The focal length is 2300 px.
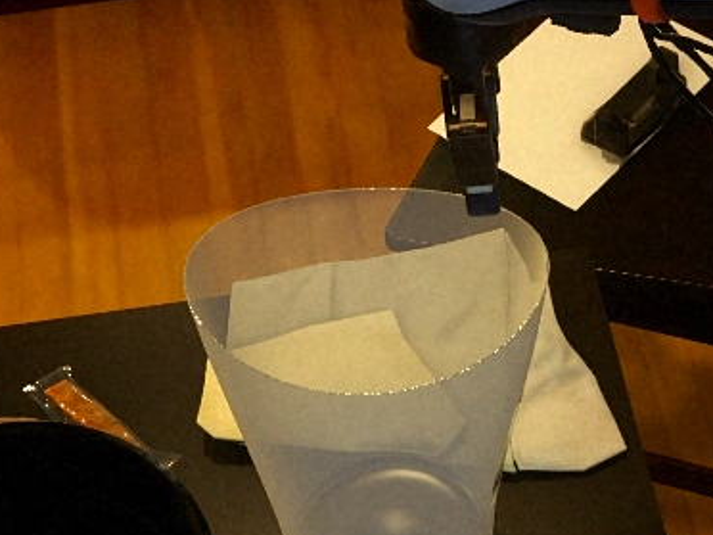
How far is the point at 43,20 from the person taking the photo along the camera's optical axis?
133.77 inches

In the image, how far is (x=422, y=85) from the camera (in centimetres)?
326.0

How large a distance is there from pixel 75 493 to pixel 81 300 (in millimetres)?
1439

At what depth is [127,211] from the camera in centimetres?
312.9

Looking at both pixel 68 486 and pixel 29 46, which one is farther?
pixel 29 46

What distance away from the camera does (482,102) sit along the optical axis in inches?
57.21

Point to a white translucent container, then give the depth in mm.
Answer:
(388, 518), 1647 mm

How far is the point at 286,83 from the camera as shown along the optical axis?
3.279m

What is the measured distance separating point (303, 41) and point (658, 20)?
84.41 inches

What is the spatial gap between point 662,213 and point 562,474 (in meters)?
0.638

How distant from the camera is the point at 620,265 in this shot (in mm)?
2397

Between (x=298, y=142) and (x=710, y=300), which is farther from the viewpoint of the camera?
(x=298, y=142)

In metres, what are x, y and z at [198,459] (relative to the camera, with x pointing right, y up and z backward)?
(-0.131, -0.158, -1.896)

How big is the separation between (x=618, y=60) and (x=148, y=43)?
966mm

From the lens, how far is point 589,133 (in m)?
2.506

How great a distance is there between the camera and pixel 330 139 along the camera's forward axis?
3200mm

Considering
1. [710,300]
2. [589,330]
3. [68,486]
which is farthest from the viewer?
[710,300]

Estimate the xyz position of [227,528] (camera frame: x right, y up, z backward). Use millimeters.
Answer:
(-104, -210, -1849)
